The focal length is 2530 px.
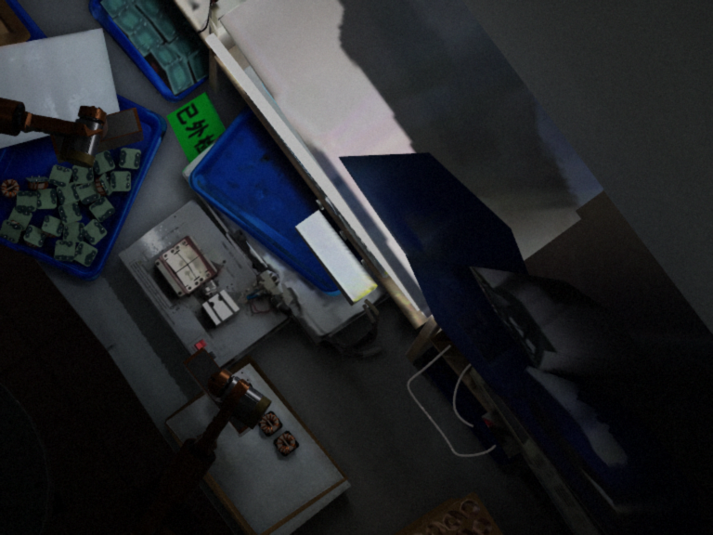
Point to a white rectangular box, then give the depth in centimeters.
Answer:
[315, 230], 420.9 centimeters

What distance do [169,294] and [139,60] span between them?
0.440m

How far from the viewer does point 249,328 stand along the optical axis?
4.455 metres

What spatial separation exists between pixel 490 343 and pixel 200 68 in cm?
89.5

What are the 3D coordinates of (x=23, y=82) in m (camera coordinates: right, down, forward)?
(-0.595, -0.331, 4.515)

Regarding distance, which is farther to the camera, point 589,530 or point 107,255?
point 107,255

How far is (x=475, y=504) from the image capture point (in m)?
4.154

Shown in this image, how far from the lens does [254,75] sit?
13.621ft

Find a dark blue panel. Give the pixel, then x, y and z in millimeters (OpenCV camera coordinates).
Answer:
(453, 233), at (153, -53, 3979)

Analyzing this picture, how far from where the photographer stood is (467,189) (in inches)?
158.12

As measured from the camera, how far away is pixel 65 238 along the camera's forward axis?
4.501 meters

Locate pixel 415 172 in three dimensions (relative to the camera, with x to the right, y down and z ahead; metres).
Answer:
(0.094, -0.152, 4.030)

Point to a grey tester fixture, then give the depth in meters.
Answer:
[208,286], 4.463 meters

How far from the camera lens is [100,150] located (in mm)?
4429

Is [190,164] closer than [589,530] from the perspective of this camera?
No

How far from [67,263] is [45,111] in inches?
10.77

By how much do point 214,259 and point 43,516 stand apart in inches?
28.09

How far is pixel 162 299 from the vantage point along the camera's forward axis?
4.453 metres

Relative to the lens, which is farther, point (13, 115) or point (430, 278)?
point (13, 115)

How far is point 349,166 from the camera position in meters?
4.033
